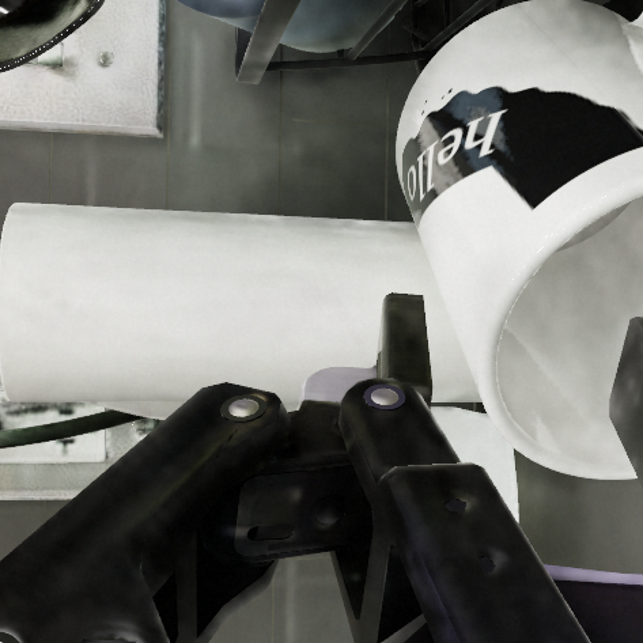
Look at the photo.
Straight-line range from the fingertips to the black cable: 22.9 cm.
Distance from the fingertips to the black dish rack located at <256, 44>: 19.4 cm.
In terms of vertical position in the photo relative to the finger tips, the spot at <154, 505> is further down.
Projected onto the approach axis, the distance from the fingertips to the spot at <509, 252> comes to 2.2 cm.
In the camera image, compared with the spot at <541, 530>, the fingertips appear higher.
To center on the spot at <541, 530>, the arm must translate right.
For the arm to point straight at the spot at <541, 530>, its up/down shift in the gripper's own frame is 16.0 cm down.
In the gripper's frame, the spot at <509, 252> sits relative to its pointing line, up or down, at 1.1 cm up.
